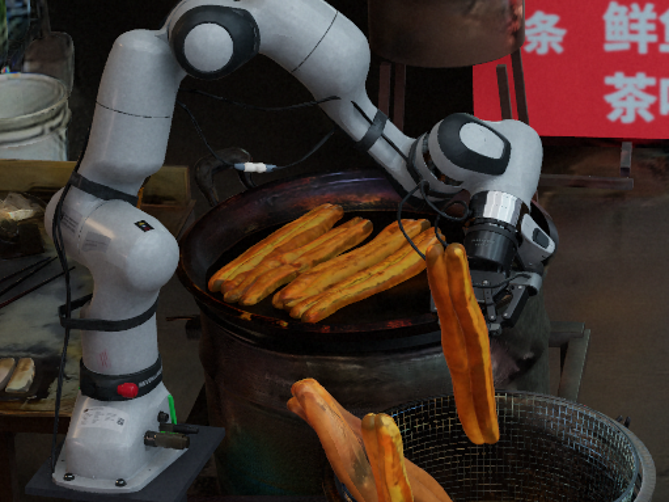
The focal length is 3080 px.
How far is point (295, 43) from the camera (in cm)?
429.8
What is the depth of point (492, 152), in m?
4.358
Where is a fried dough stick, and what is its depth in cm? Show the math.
Position in the image: (461, 355)
Edge pixels: (442, 348), (488, 338)
Size in pixels = sqrt((488 - 442)^2 + (348 - 338)^2) = 47 px
True size: about 6.8 cm
Depth = focal length * true size / size in pixels = 3080 * 6.8 / 47 = 445.6 cm
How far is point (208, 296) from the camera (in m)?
4.905
